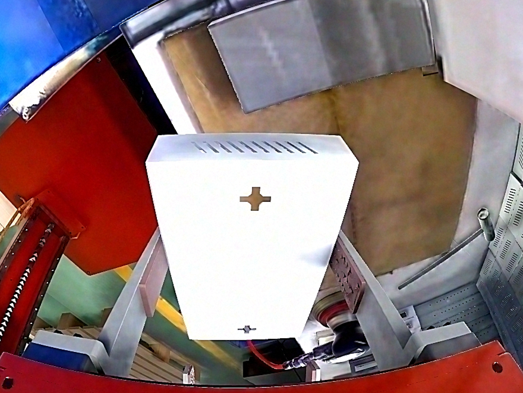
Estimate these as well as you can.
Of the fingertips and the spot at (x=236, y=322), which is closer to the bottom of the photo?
the spot at (x=236, y=322)
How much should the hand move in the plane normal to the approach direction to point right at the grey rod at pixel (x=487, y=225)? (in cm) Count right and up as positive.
(38.8, -7.3)
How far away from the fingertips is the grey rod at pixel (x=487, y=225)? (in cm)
42.1
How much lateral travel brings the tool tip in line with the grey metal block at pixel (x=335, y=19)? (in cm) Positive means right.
6.3
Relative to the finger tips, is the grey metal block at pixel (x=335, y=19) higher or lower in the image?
higher
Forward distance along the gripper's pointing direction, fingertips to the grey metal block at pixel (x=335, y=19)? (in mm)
61
